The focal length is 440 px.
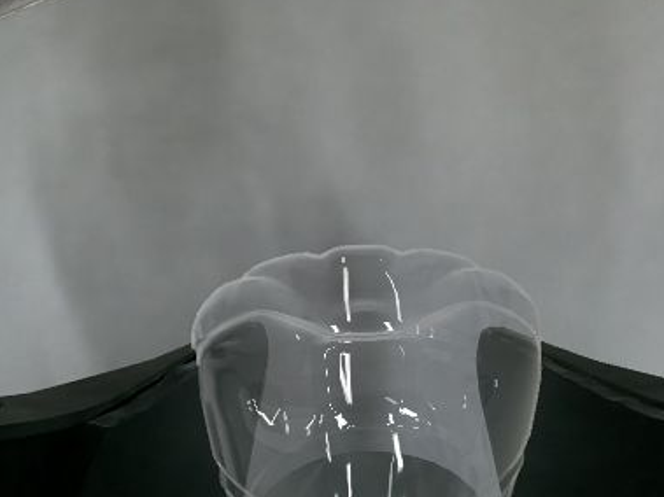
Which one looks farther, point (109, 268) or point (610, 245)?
point (610, 245)

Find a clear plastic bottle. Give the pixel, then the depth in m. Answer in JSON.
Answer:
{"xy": [400, 445], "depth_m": 0.049}

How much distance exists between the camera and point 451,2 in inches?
5.51

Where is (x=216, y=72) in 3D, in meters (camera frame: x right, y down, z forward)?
(-0.040, -0.059, 0.138)

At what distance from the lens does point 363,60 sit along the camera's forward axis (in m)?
0.142

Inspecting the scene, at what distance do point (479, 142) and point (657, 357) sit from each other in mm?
171

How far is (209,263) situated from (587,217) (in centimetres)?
15.6

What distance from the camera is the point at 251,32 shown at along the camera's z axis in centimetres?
13.6

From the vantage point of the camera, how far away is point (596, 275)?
176 millimetres

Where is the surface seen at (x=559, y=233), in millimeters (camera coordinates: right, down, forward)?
(96, -6, 168)

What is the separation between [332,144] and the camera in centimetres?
14.8

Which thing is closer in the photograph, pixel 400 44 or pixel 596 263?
pixel 400 44

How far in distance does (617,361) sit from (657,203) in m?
0.084

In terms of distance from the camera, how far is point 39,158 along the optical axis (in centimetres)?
13.6

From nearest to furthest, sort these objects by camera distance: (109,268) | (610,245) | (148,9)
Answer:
(148,9) < (109,268) < (610,245)

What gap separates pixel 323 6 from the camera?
136 mm

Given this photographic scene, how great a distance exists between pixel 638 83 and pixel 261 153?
16.8 centimetres

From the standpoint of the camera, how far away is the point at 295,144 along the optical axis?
147mm
